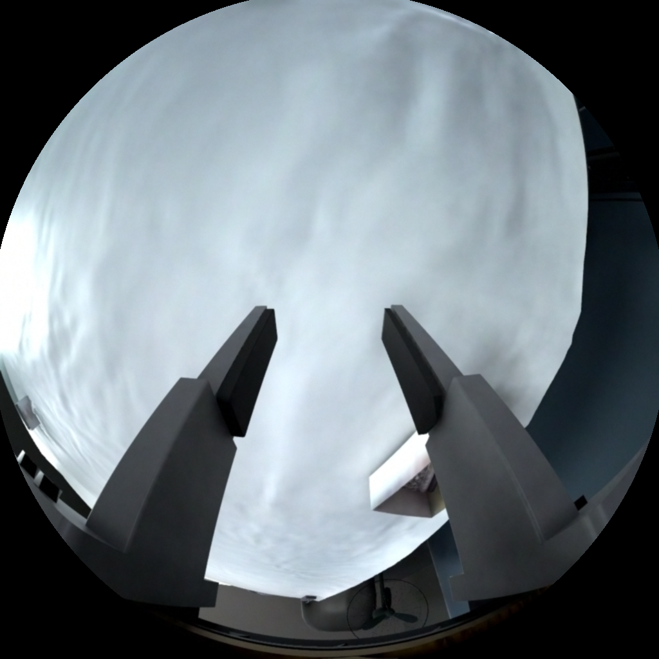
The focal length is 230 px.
[request] If you stretched a string from pixel (132, 379) straight to pixel (576, 408), how long would it be?
[reply] About 187.3 centimetres
[request] Distance of pixel (266, 334) from camera < 5 centimetres? Write 1 for yes and 0 for no.
[reply] 0
[request] Kindly provide the distance between pixel (526, 306) and pixel (246, 396).
[reply] About 23.6 centimetres
